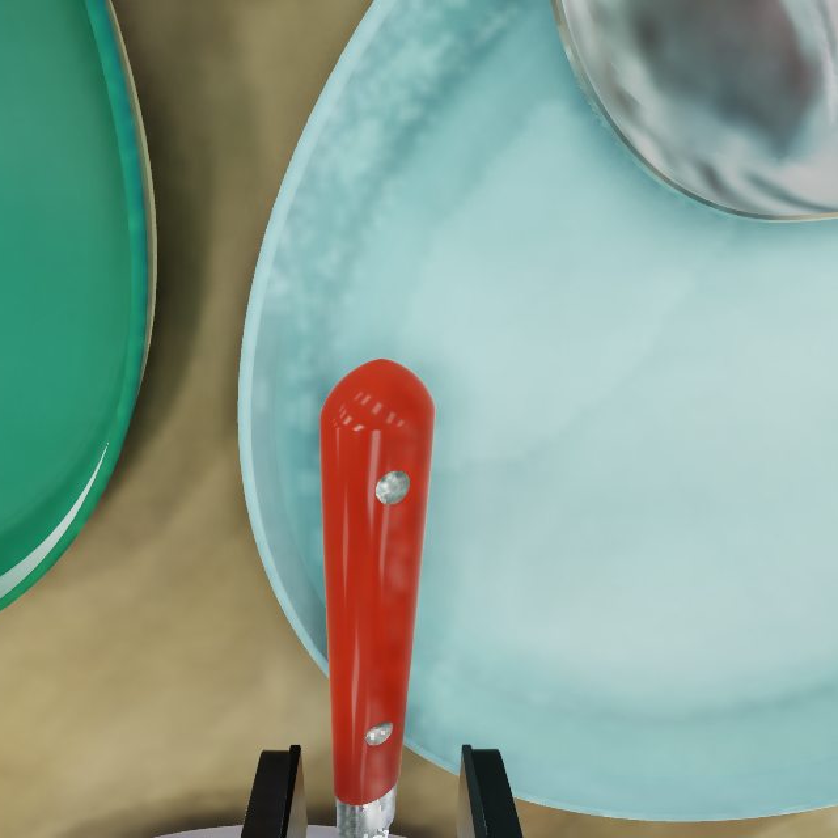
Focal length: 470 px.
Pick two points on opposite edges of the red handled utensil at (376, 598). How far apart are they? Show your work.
Actual size ≈ 1.6 cm
Edge pixels: (326, 598), (419, 598)
Size in the image = 419 − 326 = 93 px
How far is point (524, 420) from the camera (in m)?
0.09
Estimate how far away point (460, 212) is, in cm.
7.6
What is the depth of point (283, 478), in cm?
8.3
